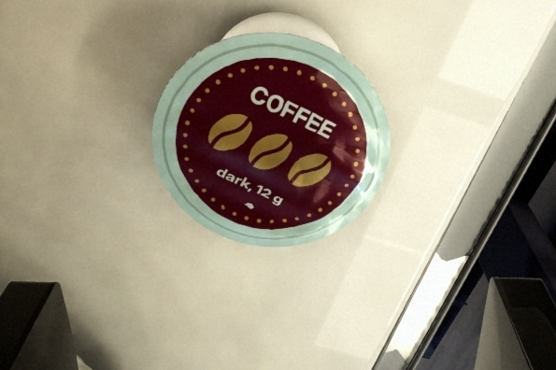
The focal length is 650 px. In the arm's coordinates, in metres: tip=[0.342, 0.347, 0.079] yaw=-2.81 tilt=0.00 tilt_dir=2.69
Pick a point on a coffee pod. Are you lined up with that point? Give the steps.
Coffee pod: pixel (256, 163)
Spot straight below the gripper: (283, 186)
Gap right in the picture ≈ -0.006 m
Gap up in the picture ≈ 0.006 m
Picture right, in the arm's axes = (cos(yaw), sin(yaw)) = (cos(-2.81), sin(-2.81)) = (-0.946, -0.326)
Picture up, in the arm's axes = (-sin(yaw), cos(yaw)) = (0.326, -0.946)
Move = gap right × picture right + gap up × picture up = -0.006 × (-0.946, -0.326) + 0.006 × (0.326, -0.946) = (0.008, -0.004) m
Goal = tip + move = (0.342, 0.347) + (0.008, -0.004) = (0.350, 0.343) m
Distance to move = √(0.008² + (-0.004)²) = 0.009 m
Lined up (within 0.02 m)? 0.009 < 0.02, so yes
